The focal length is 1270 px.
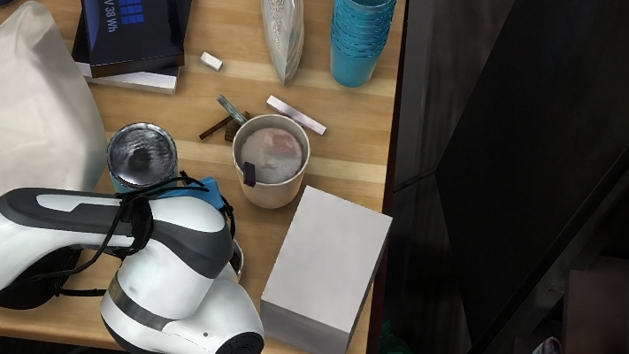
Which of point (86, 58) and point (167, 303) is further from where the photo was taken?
point (86, 58)

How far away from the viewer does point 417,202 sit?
283.8 centimetres

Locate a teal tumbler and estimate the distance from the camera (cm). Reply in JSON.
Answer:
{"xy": [120, 187], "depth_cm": 155.1}

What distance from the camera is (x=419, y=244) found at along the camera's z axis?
9.194 feet

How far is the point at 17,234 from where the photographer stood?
1.242 metres

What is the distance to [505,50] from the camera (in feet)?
7.118

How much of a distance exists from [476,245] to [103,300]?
4.135 feet

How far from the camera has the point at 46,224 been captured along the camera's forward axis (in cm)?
125.2

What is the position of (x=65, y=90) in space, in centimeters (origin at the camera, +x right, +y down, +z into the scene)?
(-32.1, -11.1, 164.1)

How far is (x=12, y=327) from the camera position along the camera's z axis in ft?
5.396

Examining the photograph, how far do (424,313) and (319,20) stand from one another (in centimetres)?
107.4

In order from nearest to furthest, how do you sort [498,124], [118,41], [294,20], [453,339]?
[294,20]
[118,41]
[498,124]
[453,339]

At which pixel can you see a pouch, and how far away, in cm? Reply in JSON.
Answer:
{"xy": [291, 34], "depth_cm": 163.6}

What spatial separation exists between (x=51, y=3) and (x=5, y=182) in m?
0.362

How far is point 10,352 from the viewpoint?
8.669 feet

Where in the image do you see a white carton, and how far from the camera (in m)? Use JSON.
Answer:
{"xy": [337, 255], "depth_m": 1.545}

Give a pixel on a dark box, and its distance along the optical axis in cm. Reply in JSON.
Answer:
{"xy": [154, 65], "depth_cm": 175.1}

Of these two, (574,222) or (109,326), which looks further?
(574,222)

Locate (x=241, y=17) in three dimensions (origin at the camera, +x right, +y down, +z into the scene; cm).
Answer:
(-10.4, -22.9, 182.8)

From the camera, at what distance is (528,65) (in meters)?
2.056

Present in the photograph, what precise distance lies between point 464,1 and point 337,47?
1.404 m
